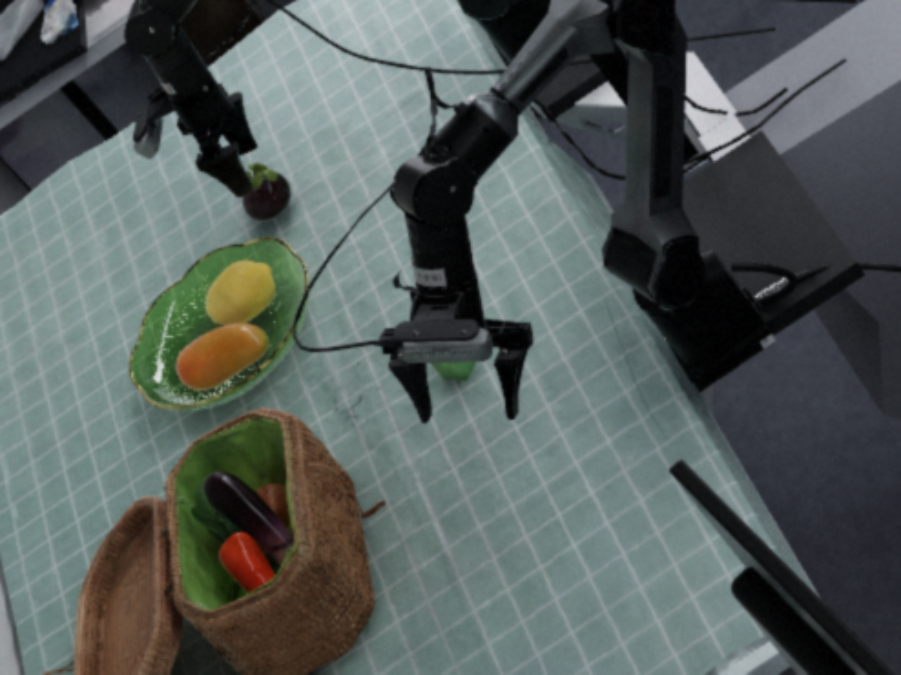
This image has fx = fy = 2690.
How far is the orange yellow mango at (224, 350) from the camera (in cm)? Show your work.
Real size: about 11.1 cm
Edge pixels: (180, 380), (258, 328)
Apparent size = sqrt((258 - 180)^2 + (380 - 328)^2) = 94 px
Depth = focal length * real size / apparent size = 2690 * 11.1 / 94 = 317.6 cm
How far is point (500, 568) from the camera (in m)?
2.669
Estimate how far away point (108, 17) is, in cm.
390.9
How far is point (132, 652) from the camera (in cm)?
281.2
